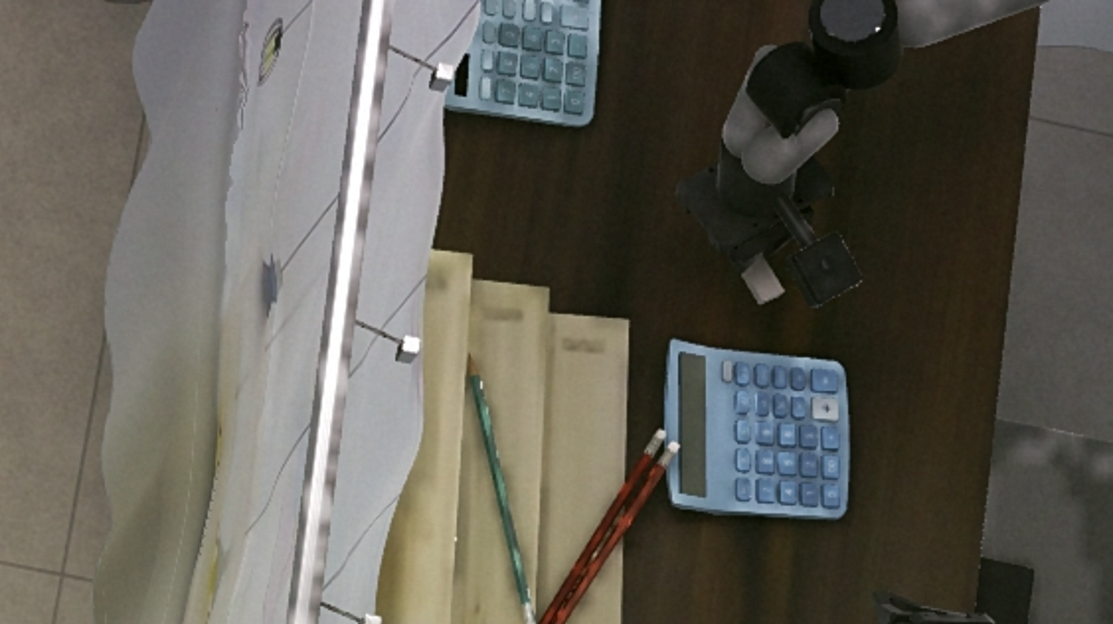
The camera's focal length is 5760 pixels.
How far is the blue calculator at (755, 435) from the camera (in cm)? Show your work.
Physical size ~ 12.6 cm
Edge pixels: (752, 515), (760, 353)
Apparent size = sqrt((760 - 752)**2 + (515 - 353)**2) = 162 px
Distance from the camera = focal length * physical size / apparent size = 5760 * 12.6 / 162 = 448.0 cm
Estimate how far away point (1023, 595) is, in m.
4.96
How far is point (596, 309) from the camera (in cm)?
434.9
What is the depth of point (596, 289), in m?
4.35
